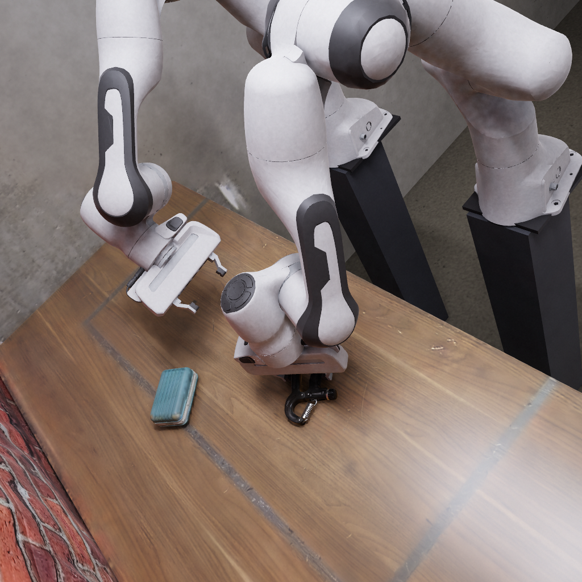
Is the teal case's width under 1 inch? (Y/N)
N

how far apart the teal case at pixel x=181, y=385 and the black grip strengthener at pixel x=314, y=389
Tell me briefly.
Straight line: 11.5 inches.

